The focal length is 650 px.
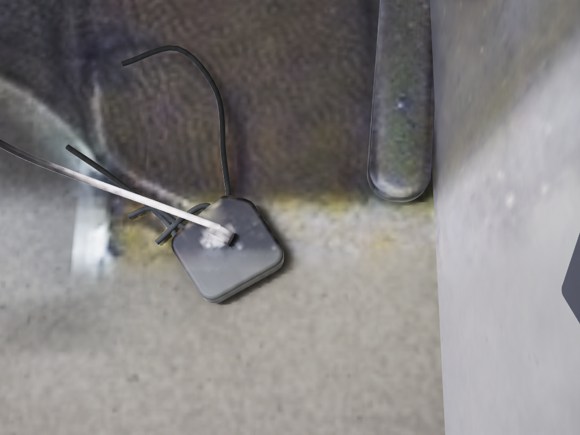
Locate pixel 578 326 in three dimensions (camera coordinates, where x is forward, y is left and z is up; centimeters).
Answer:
(38.6, -17.2, -6.5)

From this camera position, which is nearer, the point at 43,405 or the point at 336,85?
the point at 43,405

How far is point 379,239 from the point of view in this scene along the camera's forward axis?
74.9cm

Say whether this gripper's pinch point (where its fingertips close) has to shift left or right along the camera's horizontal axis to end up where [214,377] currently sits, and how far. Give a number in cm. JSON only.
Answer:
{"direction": "left", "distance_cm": 8.1}

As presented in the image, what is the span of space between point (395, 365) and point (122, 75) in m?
0.48

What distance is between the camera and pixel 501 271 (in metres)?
0.52

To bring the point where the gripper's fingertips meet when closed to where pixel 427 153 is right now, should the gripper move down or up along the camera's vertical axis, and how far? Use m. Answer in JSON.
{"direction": "up", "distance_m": 0.071}

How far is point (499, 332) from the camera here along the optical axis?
0.52m

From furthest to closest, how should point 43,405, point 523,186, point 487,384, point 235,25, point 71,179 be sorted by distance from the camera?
1. point 235,25
2. point 71,179
3. point 43,405
4. point 487,384
5. point 523,186

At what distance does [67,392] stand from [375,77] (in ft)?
1.64

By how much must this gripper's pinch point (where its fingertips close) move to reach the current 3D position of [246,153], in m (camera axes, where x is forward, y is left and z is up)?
(0.704, 0.051, 0.075)

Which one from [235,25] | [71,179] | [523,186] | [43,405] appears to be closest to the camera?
[523,186]

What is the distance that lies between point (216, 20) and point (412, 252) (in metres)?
0.38

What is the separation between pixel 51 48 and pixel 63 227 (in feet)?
0.78

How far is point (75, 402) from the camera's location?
704 millimetres

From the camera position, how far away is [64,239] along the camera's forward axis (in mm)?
752

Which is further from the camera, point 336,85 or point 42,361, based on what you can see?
point 336,85

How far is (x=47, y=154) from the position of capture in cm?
78.1

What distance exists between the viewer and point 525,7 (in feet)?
1.57

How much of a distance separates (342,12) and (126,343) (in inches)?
19.12

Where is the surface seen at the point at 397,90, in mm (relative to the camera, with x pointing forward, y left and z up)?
(763, -127, 149)

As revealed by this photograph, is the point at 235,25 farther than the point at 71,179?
Yes

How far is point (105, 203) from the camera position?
764mm

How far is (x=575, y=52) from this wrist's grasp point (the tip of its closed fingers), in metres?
0.38

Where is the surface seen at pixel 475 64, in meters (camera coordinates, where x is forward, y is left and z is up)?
(0.601, -0.172, 0.142)

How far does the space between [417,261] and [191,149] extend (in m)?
0.30

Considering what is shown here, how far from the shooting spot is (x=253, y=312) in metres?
0.73
